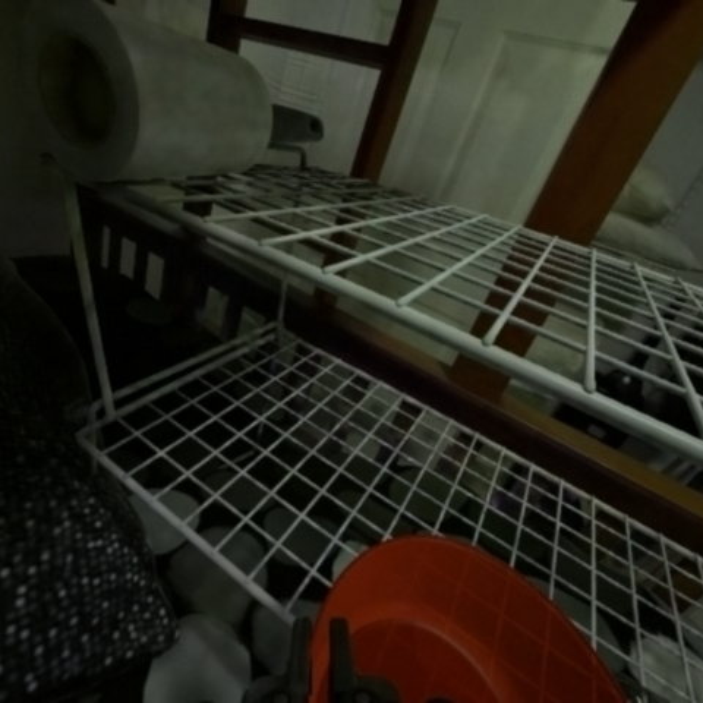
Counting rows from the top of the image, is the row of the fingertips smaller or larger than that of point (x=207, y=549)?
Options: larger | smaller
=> larger
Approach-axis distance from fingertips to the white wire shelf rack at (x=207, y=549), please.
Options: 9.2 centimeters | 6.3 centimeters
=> 9.2 centimeters
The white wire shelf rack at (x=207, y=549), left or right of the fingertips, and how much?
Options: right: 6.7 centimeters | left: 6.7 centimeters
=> left: 6.7 centimeters
